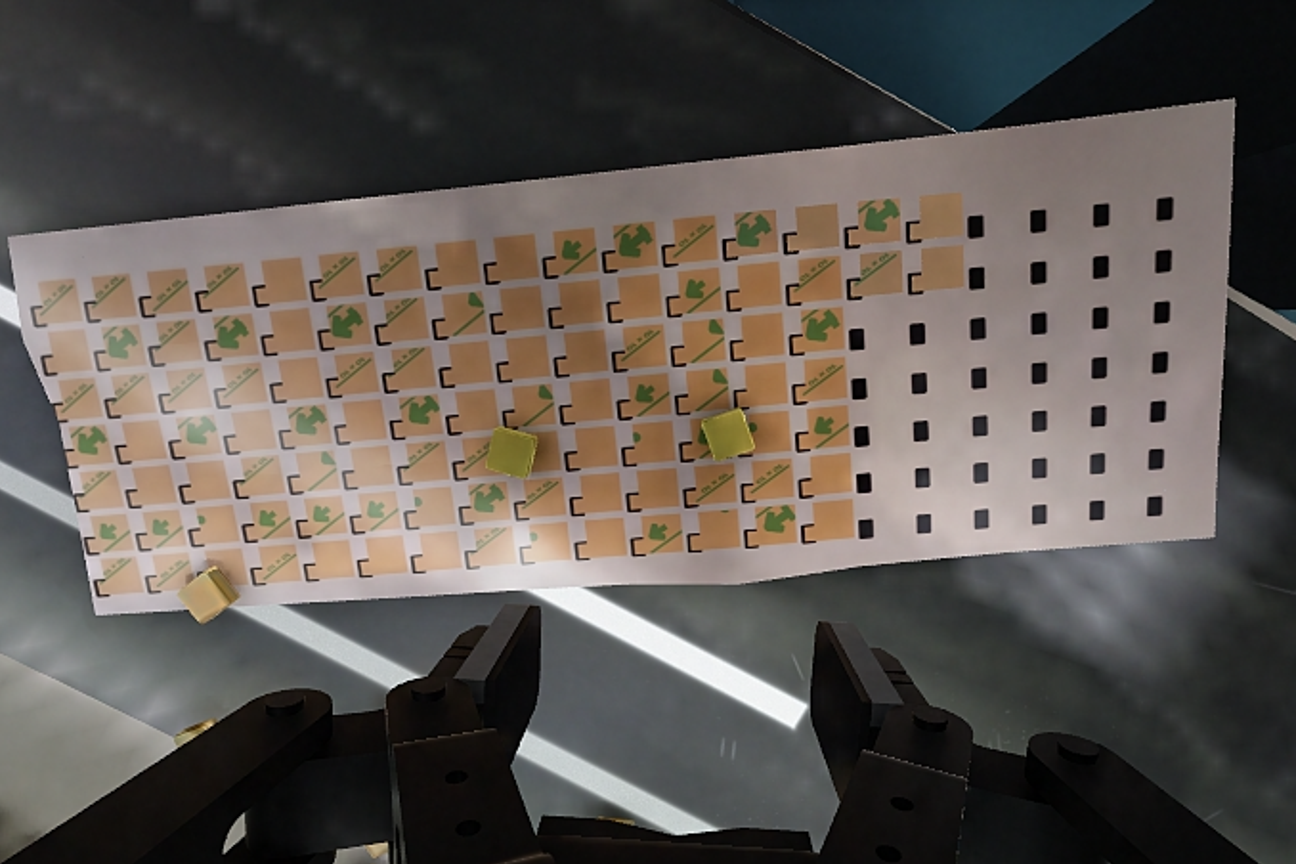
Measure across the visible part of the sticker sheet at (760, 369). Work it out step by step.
Real span: about 29.3 cm
Opposite edges: (65, 448), (1225, 317)
Span in the image = sqrt((1225 - 65)^2 + (448 - 317)^2) = 1167 px
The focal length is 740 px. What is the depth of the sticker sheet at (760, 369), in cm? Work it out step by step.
Distance from the camera = focal length * real span / span in the image = 740 * 29.3 / 1167 = 18.6 cm
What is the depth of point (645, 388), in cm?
18.6
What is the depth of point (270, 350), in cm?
18.8
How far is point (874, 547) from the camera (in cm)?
19.1
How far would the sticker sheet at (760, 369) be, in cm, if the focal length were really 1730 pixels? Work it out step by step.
Distance from the camera = focal length * real span / span in the image = 1730 * 29.3 / 1167 = 43.4 cm
